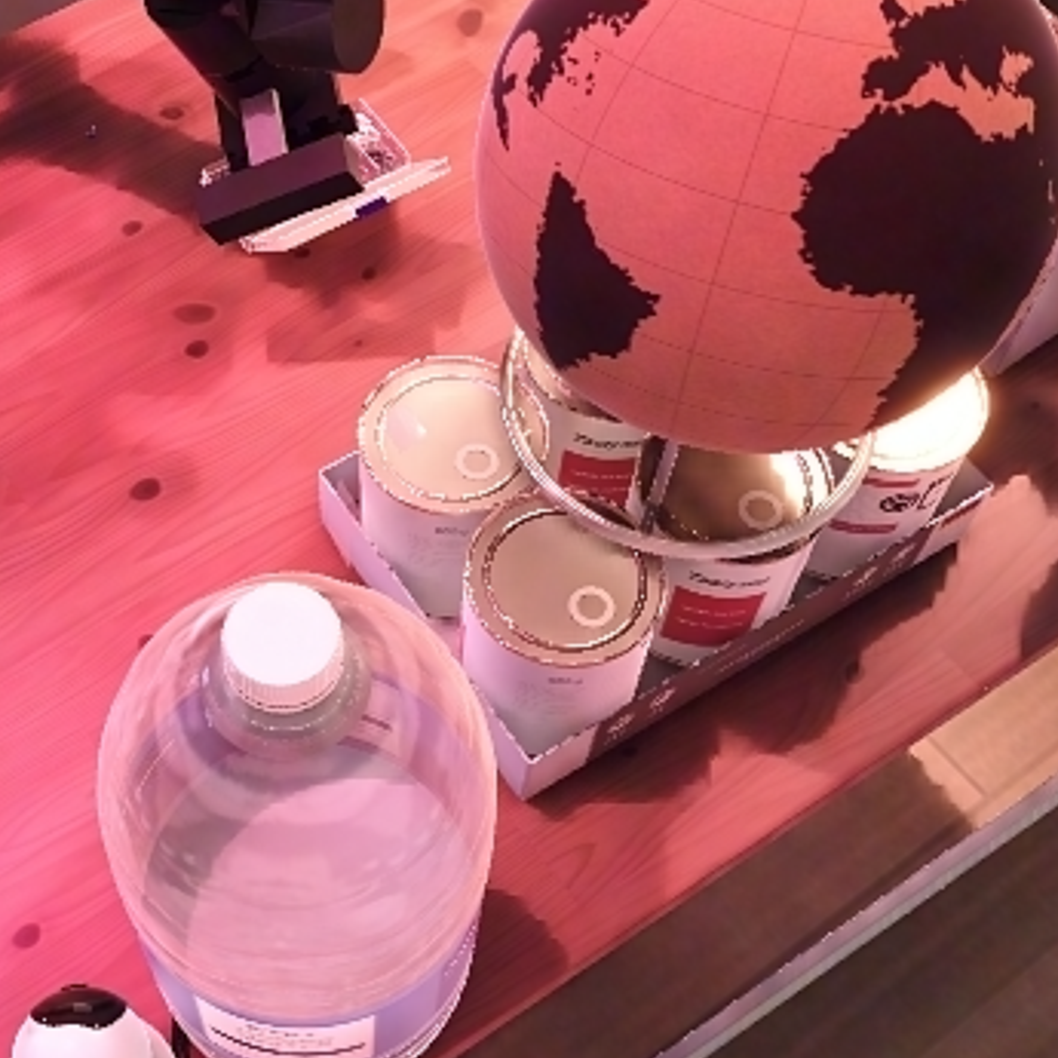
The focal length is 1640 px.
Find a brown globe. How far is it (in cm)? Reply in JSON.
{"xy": [829, 154], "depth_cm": 58.2}
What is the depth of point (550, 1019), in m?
1.52
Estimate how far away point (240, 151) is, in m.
0.95
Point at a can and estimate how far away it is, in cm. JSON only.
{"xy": [581, 611], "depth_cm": 78.5}
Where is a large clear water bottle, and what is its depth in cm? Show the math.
Location: (314, 915)
Edges: (101, 835), (492, 835)
Size in pixels = 492 - 101 = 391 px
Real size ≈ 14.3 cm
Depth = focal length * real size / size in pixels = 1640 * 14.3 / 391 = 60.0 cm
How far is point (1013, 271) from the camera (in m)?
0.62
